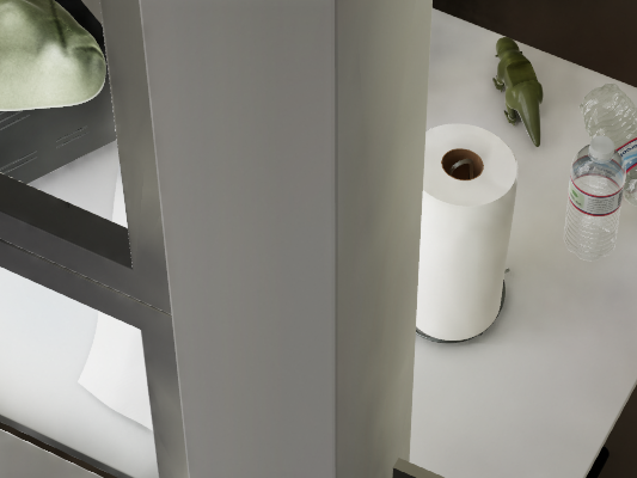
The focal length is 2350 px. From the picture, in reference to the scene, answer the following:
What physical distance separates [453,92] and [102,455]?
26.89 inches

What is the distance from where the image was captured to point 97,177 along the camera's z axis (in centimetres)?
293.6

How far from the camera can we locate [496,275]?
8.834ft

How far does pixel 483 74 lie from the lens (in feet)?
9.94

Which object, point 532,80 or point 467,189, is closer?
point 467,189

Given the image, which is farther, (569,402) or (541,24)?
(541,24)

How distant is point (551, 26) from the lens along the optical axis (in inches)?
159.68

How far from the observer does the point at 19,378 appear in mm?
2764

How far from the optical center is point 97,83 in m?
2.75

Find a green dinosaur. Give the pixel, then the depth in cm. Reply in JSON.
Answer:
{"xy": [527, 92], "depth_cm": 293.9}

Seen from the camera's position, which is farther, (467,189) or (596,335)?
(596,335)

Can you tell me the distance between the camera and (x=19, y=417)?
273.2 cm

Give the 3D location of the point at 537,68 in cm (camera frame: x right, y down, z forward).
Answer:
(28.3, -22.1, 303.5)

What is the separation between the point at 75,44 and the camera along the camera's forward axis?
9.007 feet

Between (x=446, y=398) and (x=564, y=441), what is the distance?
5.80 inches

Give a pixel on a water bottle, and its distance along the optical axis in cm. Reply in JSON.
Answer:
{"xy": [595, 214], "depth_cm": 277.2}

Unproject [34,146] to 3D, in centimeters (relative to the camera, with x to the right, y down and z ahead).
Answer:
(-34.5, -11.2, 285.2)

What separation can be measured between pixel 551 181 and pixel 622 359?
10.76 inches

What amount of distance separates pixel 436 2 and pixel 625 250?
1.31m
